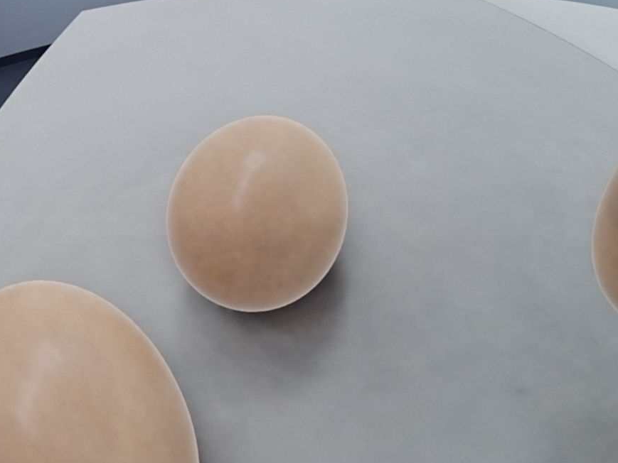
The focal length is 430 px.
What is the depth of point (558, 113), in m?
0.17
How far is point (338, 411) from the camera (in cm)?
7.6
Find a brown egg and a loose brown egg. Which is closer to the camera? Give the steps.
Brown egg: at (80, 375), depth: about 4.5 cm
Loose brown egg: at (254, 243), depth: about 7.3 cm
Compare the depths: 4.5 < 7.3
Closer to the camera: brown egg
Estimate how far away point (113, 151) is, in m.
0.15
